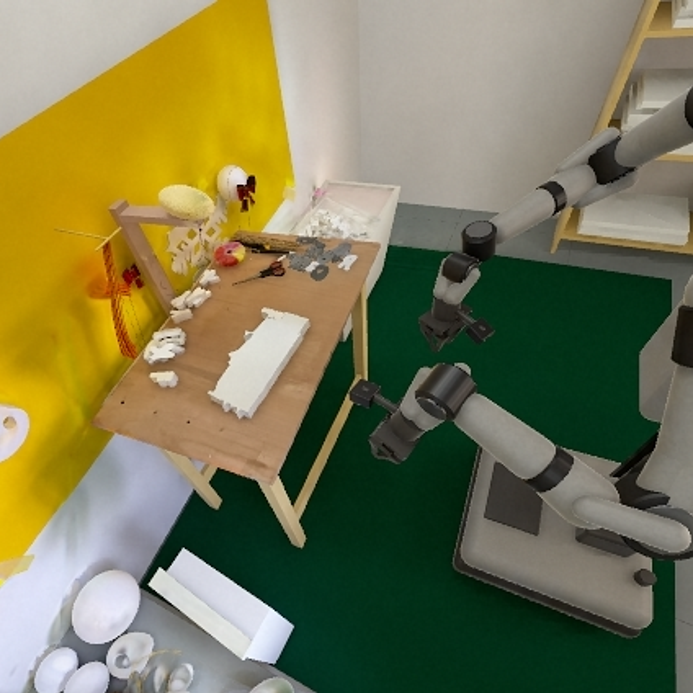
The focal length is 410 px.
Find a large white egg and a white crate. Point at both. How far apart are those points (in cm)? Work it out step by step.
Large white egg: pixel (113, 599), depth ~ 113.3 cm
White crate: pixel (383, 226), depth ~ 191.2 cm
Difference across the image ~ 163.4 cm
Depth difference = 191.2 - 113.3 = 77.9 cm
Total distance = sqrt(difference across the image**2 + depth difference**2) = sqrt(163.4**2 + 77.9**2) = 181.0 cm
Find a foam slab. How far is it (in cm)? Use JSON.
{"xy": [260, 371], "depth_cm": 97.3}
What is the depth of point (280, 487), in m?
1.082
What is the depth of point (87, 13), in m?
0.833
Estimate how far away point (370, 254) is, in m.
1.210
